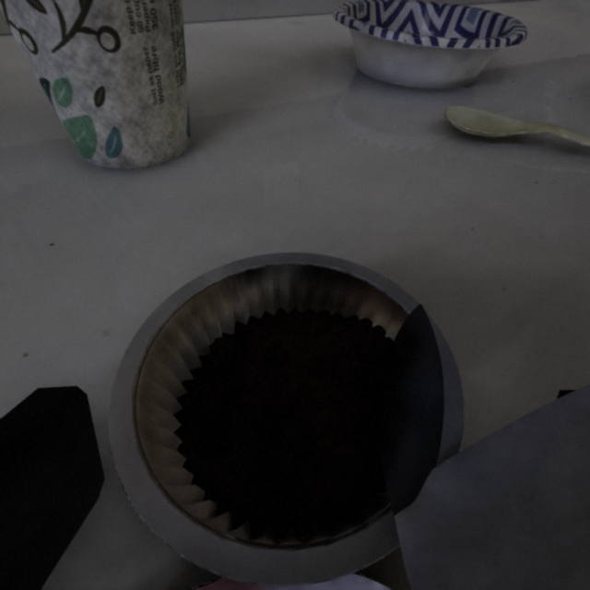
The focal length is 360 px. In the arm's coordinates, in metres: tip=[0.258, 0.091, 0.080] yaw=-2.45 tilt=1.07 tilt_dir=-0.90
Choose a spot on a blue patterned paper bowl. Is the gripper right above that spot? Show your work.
Blue patterned paper bowl: at (448, 49)
Spot straight below the gripper: (307, 445)
Error right in the picture ≈ 0.105 m
Error up in the picture ≈ 0.263 m
Picture right, in the arm's axes = (cos(yaw), sin(yaw)) = (cos(-2.45), sin(-2.45)) = (-0.770, -0.638)
Picture up, in the arm's axes = (-sin(yaw), cos(yaw)) = (0.638, -0.770)
Move = error right × picture right + error up × picture up = 0.105 × (-0.770, -0.638) + 0.263 × (0.638, -0.770) = (0.087, -0.270) m
Goal = tip + move = (0.258, 0.091) + (0.087, -0.270) = (0.345, -0.179) m
Length of the move = √(0.087² + (-0.270)²) = 0.284 m
Lined up (within 0.02 m)? 0.284 ≥ 0.02, so no
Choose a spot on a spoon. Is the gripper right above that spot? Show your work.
Spoon: at (459, 113)
Spot straight below the gripper: (307, 445)
Error right in the picture ≈ 0.103 m
Error up in the picture ≈ 0.209 m
Picture right, in the arm's axes = (cos(yaw), sin(yaw)) = (cos(-2.45), sin(-2.45)) = (-0.770, -0.638)
Picture up, in the arm's axes = (-sin(yaw), cos(yaw)) = (0.638, -0.770)
Move = error right × picture right + error up × picture up = 0.103 × (-0.770, -0.638) + 0.209 × (0.638, -0.770) = (0.054, -0.227) m
Goal = tip + move = (0.258, 0.091) + (0.054, -0.227) = (0.312, -0.136) m
Length of the move = √(0.054² + (-0.227)²) = 0.233 m
Lined up (within 0.02 m)? 0.233 ≥ 0.02, so no
